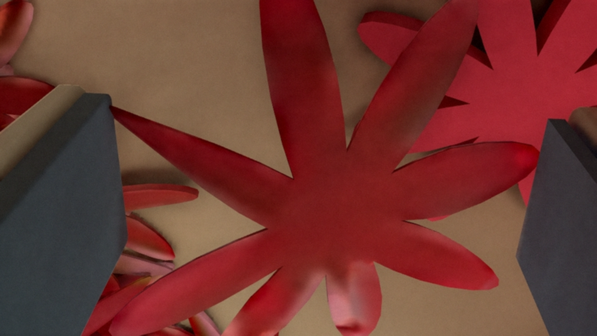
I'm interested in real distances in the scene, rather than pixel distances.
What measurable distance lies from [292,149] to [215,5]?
0.05 meters

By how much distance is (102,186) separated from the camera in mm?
74

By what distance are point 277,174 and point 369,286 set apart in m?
0.02

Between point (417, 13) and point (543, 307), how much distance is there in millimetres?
62

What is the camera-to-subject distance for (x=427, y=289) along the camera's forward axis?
0.16 metres

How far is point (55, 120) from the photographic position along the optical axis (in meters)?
0.07

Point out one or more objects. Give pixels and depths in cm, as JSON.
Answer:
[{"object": "red cutout", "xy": [304, 217], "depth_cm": 8.1}]

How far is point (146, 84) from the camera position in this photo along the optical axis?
5.06 inches

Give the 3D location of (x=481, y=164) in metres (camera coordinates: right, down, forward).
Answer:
(0.023, 0.000, 0.079)

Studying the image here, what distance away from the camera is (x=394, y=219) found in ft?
0.27

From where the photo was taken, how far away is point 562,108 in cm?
11.4

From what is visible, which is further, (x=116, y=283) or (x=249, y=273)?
(x=116, y=283)

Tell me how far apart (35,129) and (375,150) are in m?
0.04

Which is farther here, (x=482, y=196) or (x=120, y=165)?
(x=120, y=165)

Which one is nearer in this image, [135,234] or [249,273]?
[249,273]

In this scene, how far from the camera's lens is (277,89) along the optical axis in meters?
0.07

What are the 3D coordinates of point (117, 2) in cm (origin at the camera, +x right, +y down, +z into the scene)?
(-3.4, -3.1, 11.8)

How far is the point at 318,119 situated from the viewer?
0.07 m
